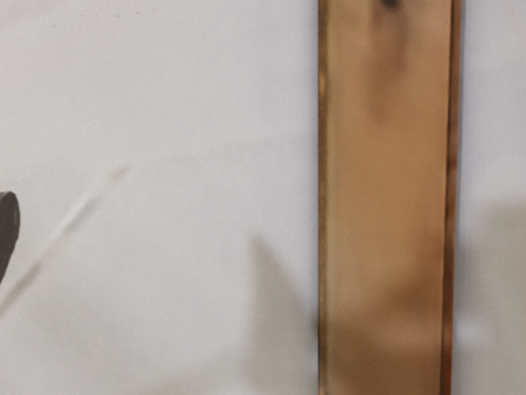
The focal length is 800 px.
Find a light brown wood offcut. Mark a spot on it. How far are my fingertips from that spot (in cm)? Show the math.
Where the fingertips would meet: pixel (321, 172), depth ≈ 13.5 cm
Light brown wood offcut: pixel (372, 161), depth ≈ 21.5 cm
Ahead = object depth - fingertip depth = 21.5 - 13.5 = 8.0 cm
Right of the fingertips ≈ 2.5 cm
Down from the fingertips ≈ -0.3 cm
Distance = √(ahead² + right² + down²) = √(8.0² + 2.5² + (-0.3)²) = 8.4 cm
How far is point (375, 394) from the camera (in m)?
0.227
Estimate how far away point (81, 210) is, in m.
0.267
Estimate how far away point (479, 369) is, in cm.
24.7
